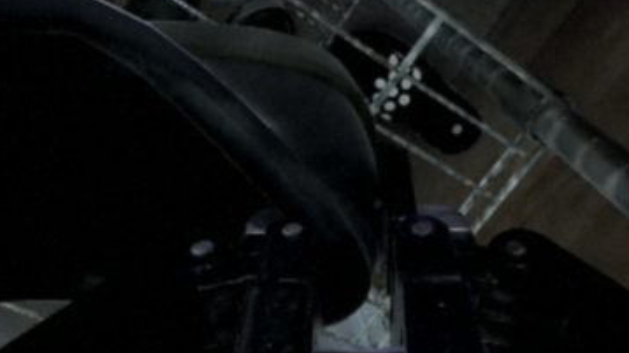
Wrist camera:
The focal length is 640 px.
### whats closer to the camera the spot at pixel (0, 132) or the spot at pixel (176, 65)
spot at pixel (176, 65)

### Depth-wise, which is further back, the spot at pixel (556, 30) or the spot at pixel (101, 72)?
spot at pixel (556, 30)

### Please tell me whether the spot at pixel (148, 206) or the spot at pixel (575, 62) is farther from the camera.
spot at pixel (575, 62)

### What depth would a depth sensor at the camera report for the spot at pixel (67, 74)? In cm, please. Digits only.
18

